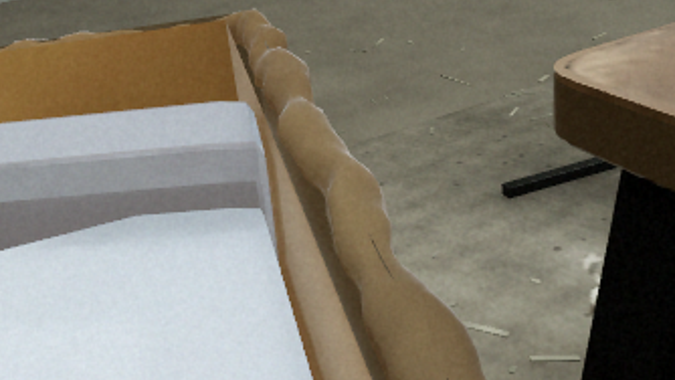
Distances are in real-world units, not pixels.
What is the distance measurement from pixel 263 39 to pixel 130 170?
56mm

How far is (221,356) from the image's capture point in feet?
0.446

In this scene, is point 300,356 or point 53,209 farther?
point 53,209

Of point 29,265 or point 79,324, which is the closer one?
point 79,324

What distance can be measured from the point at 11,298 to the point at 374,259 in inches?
3.50

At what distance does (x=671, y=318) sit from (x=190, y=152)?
146 mm

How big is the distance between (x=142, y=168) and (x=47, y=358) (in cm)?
4.0

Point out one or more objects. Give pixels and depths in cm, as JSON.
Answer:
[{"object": "black bar", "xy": [572, 172], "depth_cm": 151.2}]

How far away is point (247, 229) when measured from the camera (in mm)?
174

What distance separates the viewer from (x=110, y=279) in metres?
0.160

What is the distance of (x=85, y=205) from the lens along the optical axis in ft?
0.596

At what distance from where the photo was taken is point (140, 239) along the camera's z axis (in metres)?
0.174

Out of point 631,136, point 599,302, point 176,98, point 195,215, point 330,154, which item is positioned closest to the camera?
point 330,154

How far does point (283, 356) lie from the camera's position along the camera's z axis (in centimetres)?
13.5

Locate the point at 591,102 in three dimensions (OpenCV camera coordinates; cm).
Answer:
(6.4, -2.2, 21.2)

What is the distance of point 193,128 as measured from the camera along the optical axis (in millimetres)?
159

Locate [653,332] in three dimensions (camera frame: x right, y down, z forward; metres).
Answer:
(0.088, 0.040, 0.238)

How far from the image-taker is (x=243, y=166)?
15.7 cm
